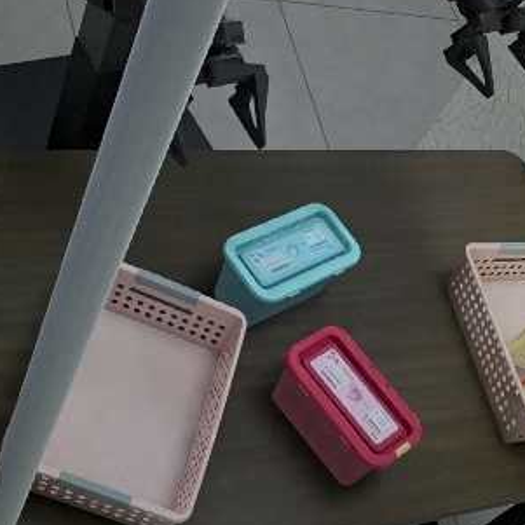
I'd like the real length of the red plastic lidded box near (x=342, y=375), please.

Roughly 0.18m at its longest.

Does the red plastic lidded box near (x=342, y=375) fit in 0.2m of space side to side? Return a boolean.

True

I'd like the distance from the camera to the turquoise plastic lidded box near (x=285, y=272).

Somewhere near 1.32m.

